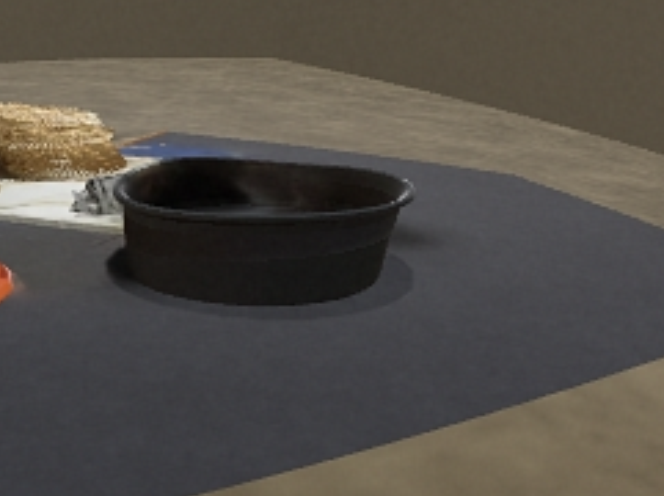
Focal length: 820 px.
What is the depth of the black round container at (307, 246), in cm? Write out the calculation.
True span ≈ 40.6 cm
Opposite edges: (123, 231), (391, 231)
Apparent span = 391 − 123 = 268 px
Distance from the camera = focal length × true span ÷ apparent span = 820 × 40.6 ÷ 268 = 124.2 cm
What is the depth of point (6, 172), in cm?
183.1
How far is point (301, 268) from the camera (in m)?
1.165
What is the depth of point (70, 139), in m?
1.761
